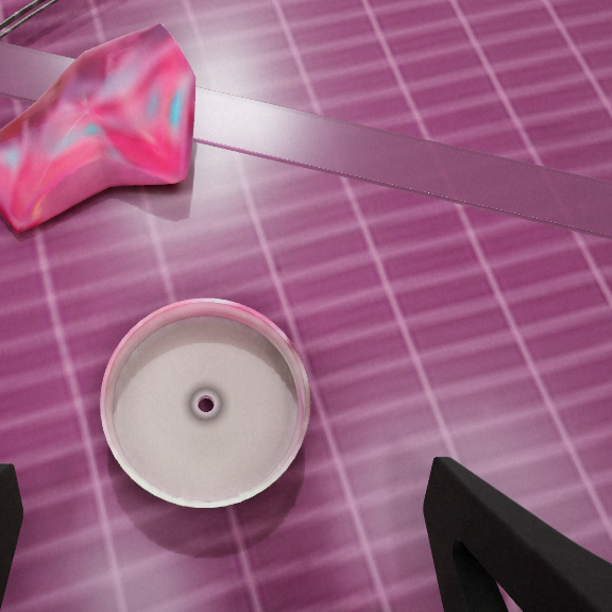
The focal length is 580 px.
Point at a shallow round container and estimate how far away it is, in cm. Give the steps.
Pixel: (235, 364)
Opposite edges: (100, 403), (310, 403)
Span in pixels = 310 - 100 = 210 px
Real span ~ 5.2 cm
Distance = focal length * real span / span in pixels = 580 * 5.2 / 210 = 14.4 cm
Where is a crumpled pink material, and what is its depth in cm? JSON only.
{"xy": [139, 101], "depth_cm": 17.1}
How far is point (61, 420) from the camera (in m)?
0.15
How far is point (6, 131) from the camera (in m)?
0.18
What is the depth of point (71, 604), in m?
0.14
